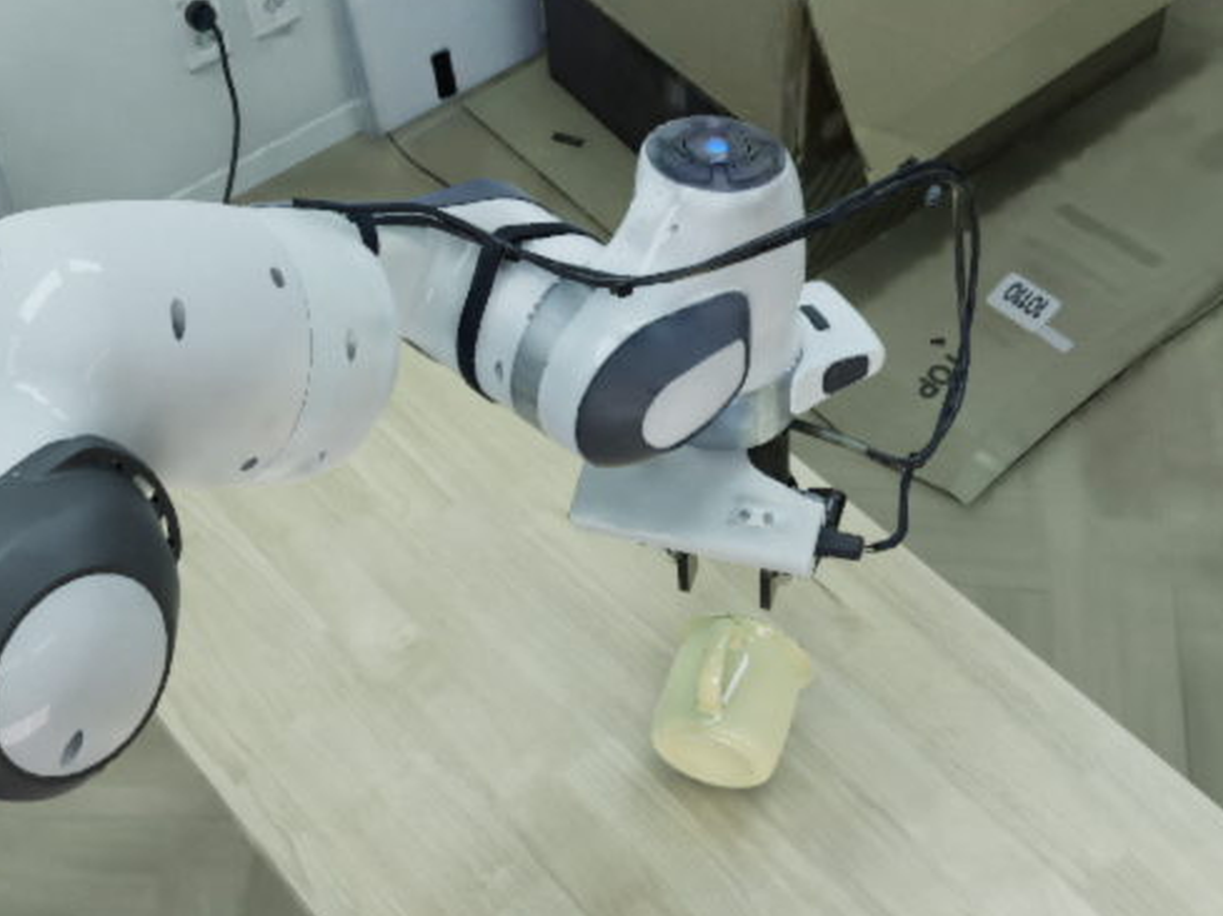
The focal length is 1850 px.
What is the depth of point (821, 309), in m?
1.025
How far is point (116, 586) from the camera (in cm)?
57.6
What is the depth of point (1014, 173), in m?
2.625
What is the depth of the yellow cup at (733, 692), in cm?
128.1
